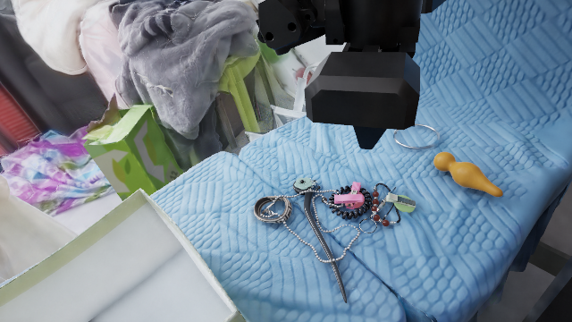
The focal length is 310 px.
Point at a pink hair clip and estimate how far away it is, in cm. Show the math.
Pixel: (344, 199)
Edge pixels: (334, 200), (363, 200)
Size in pixels = 363 − 334 = 29 px
Actual size ≈ 3.6 cm
Depth = focal length × actual size / size in pixels = 310 × 3.6 / 29 = 38.5 cm
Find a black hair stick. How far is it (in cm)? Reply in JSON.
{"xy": [315, 230], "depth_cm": 35.8}
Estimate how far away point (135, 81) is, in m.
0.851
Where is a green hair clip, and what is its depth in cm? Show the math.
Pixel: (399, 203)
Edge pixels: (387, 195), (414, 209)
Size in pixels = √((414 − 387)² + (209 − 195)²) = 30 px
Actual size ≈ 3.7 cm
Depth = focal length × actual size / size in pixels = 310 × 3.7 / 30 = 38.2 cm
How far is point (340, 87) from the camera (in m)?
0.163
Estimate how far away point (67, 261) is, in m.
0.284
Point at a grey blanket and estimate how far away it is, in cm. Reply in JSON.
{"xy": [175, 38], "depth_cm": 73.2}
